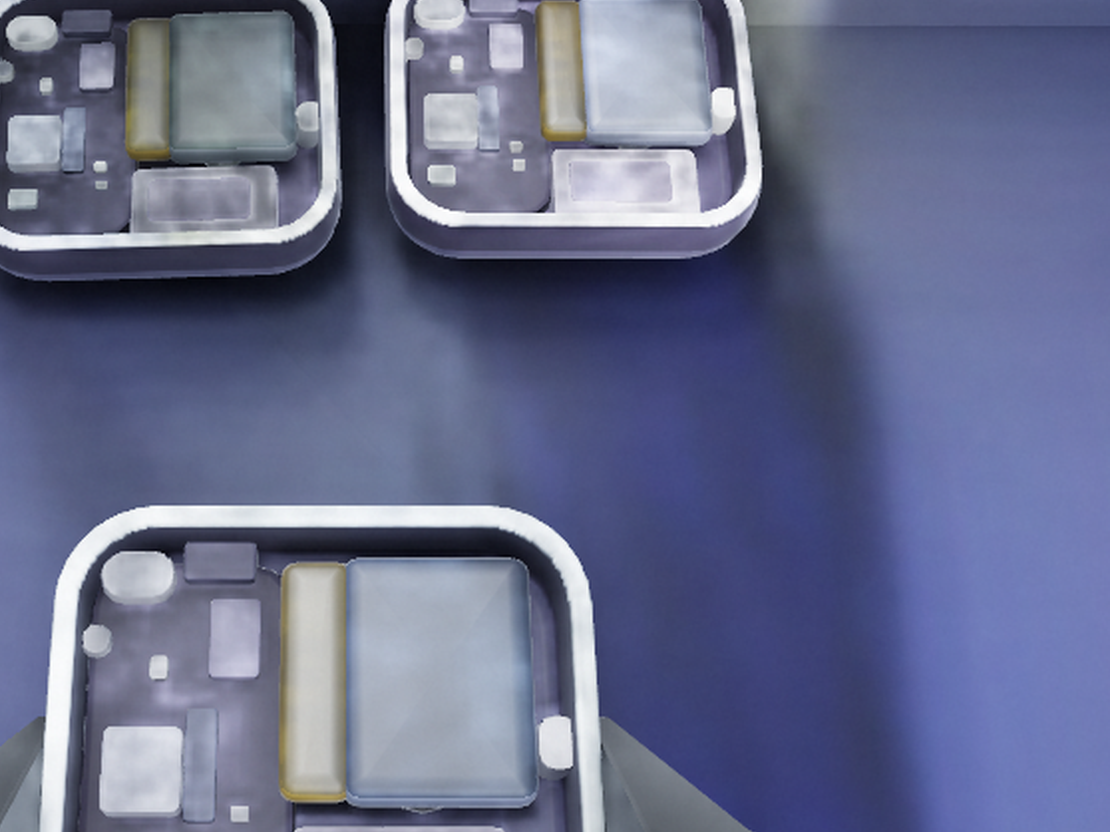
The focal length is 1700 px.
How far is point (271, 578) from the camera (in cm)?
14.3
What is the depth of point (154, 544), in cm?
14.3
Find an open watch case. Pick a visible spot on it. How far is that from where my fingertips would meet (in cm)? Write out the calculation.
Where the fingertips would meet: pixel (323, 740), depth ~ 14.5 cm
Open watch case: pixel (261, 729), depth ~ 13.7 cm
Ahead = object depth - fingertip depth = 13.7 - 14.5 = -0.8 cm
Right of the fingertips ~ -0.5 cm
Down from the fingertips ~ -0.3 cm
Distance = sqrt(ahead**2 + right**2 + down**2) = sqrt((-0.8)**2 + (-0.5)**2 + (-0.3)**2) = 1.0 cm
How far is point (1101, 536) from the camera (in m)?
0.195
